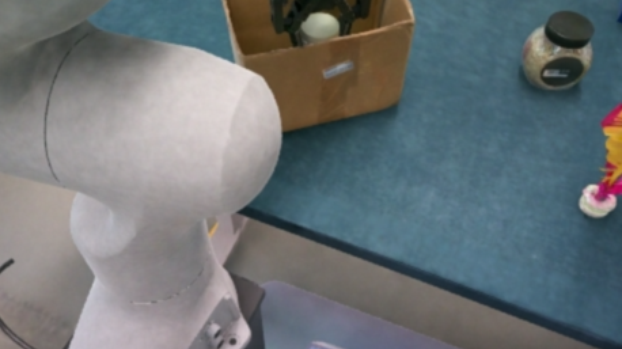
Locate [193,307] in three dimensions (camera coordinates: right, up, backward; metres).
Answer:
(-0.113, -0.128, -0.546)

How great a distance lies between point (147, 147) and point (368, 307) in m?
1.221

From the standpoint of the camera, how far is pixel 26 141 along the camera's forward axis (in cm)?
34.0

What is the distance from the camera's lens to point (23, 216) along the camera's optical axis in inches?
62.99

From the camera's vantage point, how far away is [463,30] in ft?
3.184

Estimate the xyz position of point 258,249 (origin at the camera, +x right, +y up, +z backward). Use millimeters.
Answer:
(-143, -204, -1559)

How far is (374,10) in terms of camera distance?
859 millimetres

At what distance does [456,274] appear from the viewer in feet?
2.300

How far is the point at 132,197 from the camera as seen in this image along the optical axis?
0.352m

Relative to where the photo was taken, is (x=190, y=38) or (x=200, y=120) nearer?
(x=200, y=120)

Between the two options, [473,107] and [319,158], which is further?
[473,107]

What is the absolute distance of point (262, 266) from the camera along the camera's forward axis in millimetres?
1528

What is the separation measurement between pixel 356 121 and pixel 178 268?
16.97 inches

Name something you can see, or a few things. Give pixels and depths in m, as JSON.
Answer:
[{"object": "colourful feather shuttlecock", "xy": [618, 143], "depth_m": 0.665}]

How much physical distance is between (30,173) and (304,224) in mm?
418

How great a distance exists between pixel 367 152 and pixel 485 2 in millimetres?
415

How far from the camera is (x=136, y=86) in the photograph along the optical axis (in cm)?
32.9

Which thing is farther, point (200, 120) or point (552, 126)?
point (552, 126)
